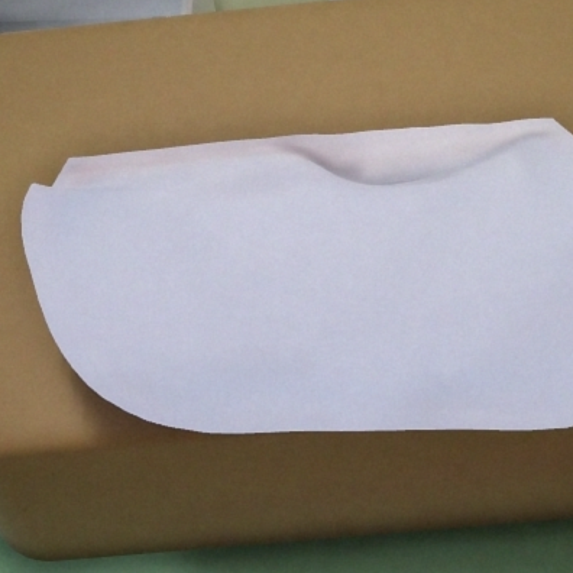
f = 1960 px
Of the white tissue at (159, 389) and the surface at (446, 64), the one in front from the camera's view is the white tissue at (159, 389).
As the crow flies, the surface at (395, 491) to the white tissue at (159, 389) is 84 mm.
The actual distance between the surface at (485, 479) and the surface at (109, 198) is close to 101 mm.
